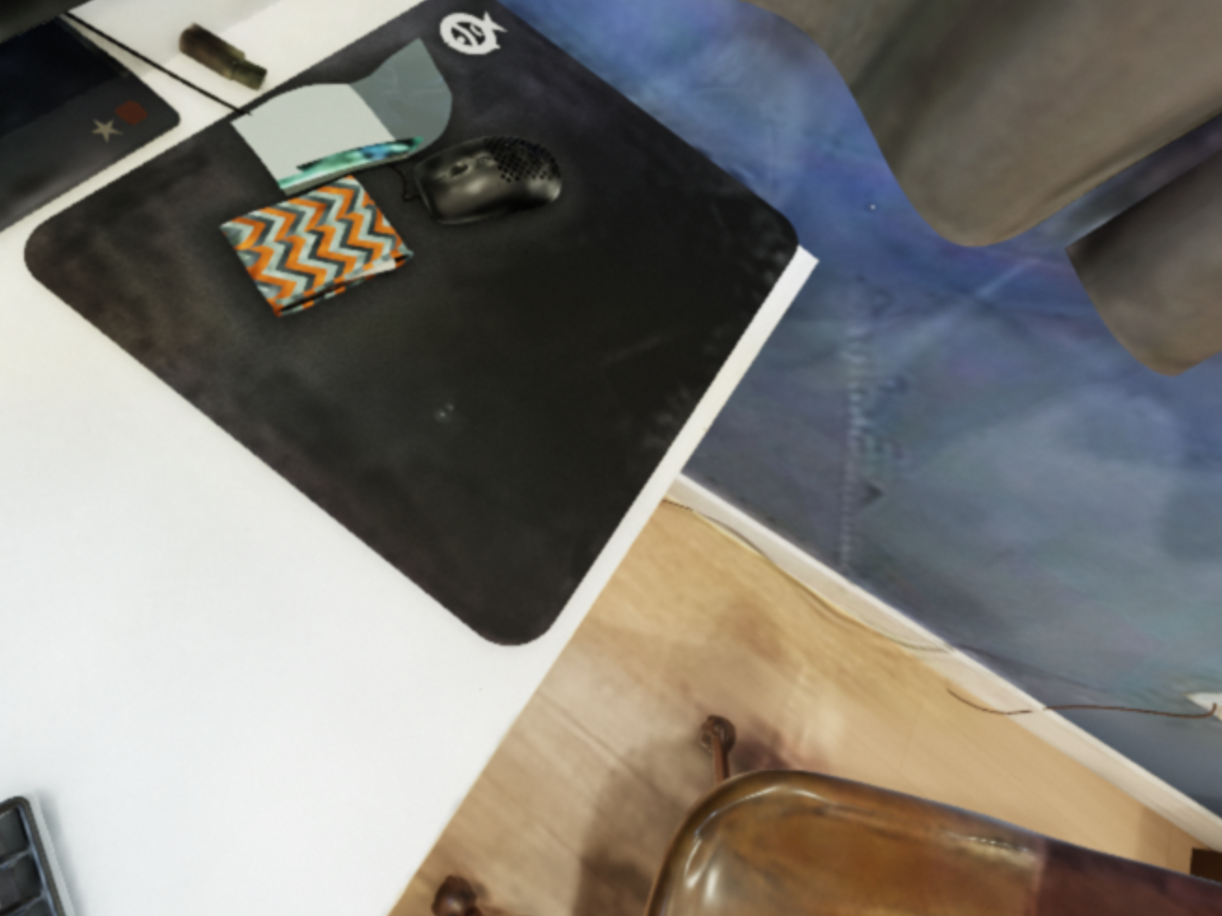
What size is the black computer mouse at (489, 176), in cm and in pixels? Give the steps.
Actual size ≈ 11.3 cm
Opposite edges: (420, 190), (557, 163)
Size in pixels = √((557 − 420)² + (190 − 163)²) = 140 px
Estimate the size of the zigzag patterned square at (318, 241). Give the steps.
Actual size ≈ 9.8 cm
Opposite edges: (250, 272), (382, 213)
Size in pixels = √((382 − 250)² + (272 − 213)²) = 145 px
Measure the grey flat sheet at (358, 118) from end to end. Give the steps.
Actual size ≈ 14.8 cm
Opposite edges: (261, 159), (446, 83)
Size in pixels = √((446 − 261)² + (159 − 83)²) = 200 px
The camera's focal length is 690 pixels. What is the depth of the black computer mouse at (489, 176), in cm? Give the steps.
Depth = focal length × actual size ÷ size in pixels = 690 × 11.3 ÷ 140 = 55.7 cm
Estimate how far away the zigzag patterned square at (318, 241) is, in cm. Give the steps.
Depth = focal length × actual size ÷ size in pixels = 690 × 9.8 ÷ 145 = 46.6 cm
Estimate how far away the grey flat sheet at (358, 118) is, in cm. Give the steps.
Depth = focal length × actual size ÷ size in pixels = 690 × 14.8 ÷ 200 = 51.1 cm
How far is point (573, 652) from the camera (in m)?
1.131
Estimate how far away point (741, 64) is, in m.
0.633
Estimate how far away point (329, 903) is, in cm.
33.7
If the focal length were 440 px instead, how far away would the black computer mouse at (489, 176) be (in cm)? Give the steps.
Depth = focal length × actual size ÷ size in pixels = 440 × 11.3 ÷ 140 = 35.5 cm
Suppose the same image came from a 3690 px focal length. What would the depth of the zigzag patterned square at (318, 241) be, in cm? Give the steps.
Depth = focal length × actual size ÷ size in pixels = 3690 × 9.8 ÷ 145 = 249.4 cm
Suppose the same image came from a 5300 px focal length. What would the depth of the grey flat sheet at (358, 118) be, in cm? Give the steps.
Depth = focal length × actual size ÷ size in pixels = 5300 × 14.8 ÷ 200 = 392.2 cm
